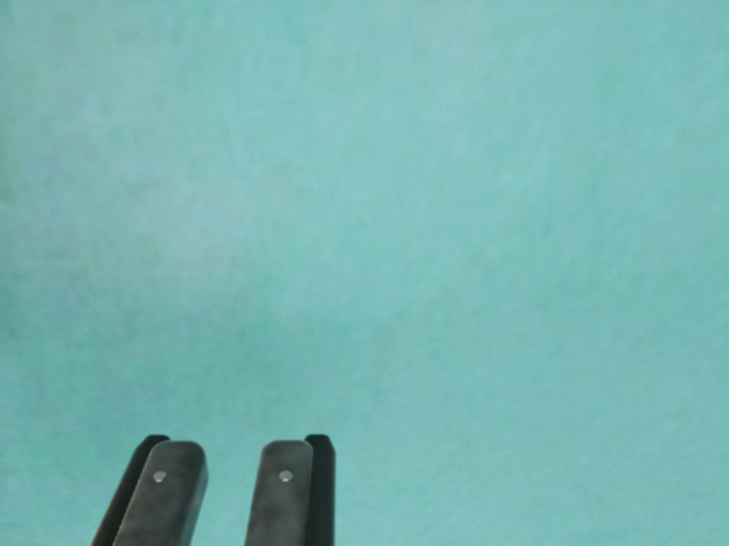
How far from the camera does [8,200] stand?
0.590ft

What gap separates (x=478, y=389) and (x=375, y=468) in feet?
0.15

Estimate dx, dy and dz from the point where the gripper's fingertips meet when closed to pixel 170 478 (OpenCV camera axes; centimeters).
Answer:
(-1.4, 0.0, -1.5)

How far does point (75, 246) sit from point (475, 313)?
0.377ft

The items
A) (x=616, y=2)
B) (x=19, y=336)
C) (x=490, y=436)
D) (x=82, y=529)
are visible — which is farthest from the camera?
(x=82, y=529)

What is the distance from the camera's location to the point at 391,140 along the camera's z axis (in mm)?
172

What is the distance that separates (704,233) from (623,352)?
0.140 feet

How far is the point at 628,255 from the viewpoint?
18.9 centimetres

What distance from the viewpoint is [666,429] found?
220 mm

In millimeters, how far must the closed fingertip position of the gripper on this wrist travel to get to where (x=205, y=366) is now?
83

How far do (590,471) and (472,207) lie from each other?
0.11 metres

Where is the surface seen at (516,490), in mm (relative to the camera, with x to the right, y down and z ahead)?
(53, 76, 233)

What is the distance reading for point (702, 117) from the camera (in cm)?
17.0

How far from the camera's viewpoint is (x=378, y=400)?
214 mm

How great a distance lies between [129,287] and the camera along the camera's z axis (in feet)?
0.63

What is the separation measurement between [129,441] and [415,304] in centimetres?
10.6

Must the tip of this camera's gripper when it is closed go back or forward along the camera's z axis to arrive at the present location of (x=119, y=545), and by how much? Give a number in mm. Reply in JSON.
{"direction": "back", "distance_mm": 27}

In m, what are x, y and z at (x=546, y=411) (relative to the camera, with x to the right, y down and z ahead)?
(0.058, 0.044, 0.216)

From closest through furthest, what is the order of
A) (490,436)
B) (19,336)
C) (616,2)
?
(616,2) < (19,336) < (490,436)

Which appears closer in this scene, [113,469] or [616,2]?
[616,2]

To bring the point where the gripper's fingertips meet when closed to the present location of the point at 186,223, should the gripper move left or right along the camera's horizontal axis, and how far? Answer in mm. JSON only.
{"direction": "left", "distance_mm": 29}

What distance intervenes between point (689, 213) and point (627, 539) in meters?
0.13

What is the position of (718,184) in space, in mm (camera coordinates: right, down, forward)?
(94, -23, 179)

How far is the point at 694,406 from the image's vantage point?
21.5 cm

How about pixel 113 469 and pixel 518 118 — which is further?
pixel 113 469

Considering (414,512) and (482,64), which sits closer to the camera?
(482,64)

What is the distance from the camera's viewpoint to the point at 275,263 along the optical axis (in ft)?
0.62
